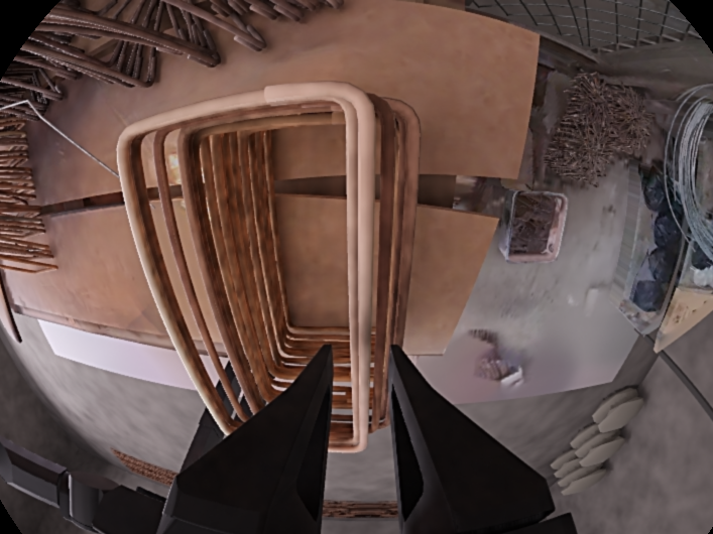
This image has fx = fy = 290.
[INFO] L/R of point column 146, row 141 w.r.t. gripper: left
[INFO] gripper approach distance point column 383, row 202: 2.4 cm
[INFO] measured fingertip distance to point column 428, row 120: 18.4 cm
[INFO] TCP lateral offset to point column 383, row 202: 0.8 cm to the right
